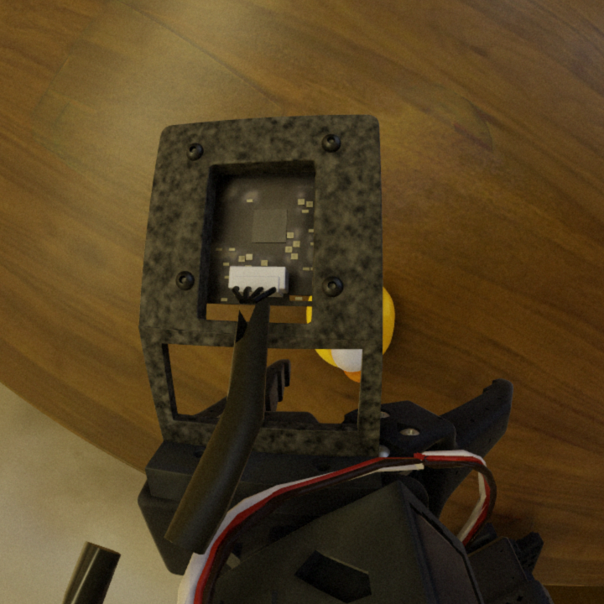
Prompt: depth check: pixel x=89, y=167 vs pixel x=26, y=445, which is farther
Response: pixel x=26, y=445

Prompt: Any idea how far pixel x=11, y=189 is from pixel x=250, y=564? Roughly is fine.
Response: 29 centimeters

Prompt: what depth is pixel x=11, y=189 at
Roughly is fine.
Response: 24 centimeters

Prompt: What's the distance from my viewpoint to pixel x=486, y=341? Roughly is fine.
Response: 25 centimeters

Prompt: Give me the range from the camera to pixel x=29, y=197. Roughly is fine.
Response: 24 centimeters

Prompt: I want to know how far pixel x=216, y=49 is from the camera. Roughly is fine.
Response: 21 centimeters

